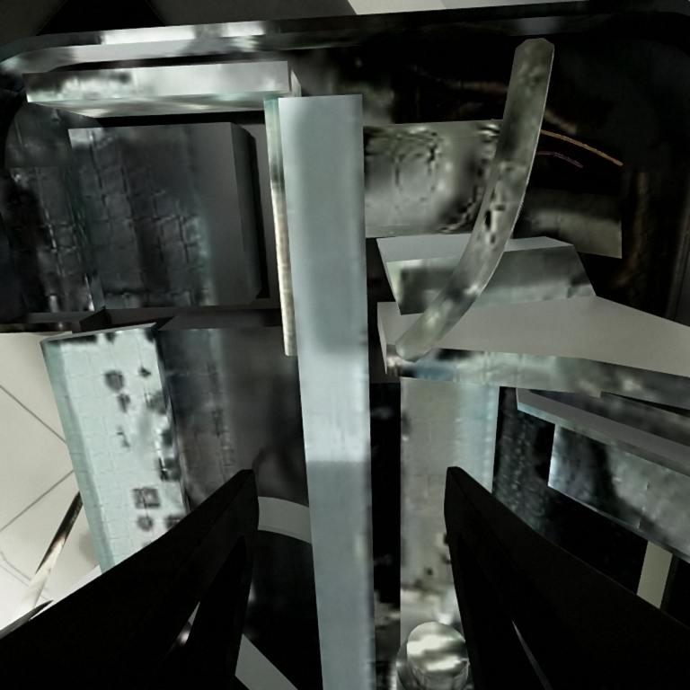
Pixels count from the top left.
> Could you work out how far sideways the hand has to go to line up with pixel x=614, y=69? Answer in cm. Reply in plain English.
Centering the tool tip on pixel x=614, y=69 calls for a sideways translation of 8.8cm right.
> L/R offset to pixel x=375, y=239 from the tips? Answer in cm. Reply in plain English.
The side-to-side move that centers the gripper on pixel x=375, y=239 is 0.9cm right.
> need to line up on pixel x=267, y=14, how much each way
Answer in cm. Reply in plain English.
The alignment correction needed for pixel x=267, y=14 in the gripper frame is 7.0cm left and 15.7cm up.
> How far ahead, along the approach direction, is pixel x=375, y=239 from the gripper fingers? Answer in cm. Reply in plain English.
Looking down the gripper's axis, the fingertips are behind pixel x=375, y=239 by 9.2cm.
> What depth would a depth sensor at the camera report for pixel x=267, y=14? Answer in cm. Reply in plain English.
Pixel x=267, y=14 appears at a camera distance of 39.6cm.
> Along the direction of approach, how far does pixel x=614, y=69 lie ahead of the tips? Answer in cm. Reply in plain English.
Counting only the direction the gripper points, pixel x=614, y=69 is ahead of the jaw tips by 9.8cm.
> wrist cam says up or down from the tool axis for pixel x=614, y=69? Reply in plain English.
To point straight at pixel x=614, y=69, the robot's hand shifts in its camera picture up.
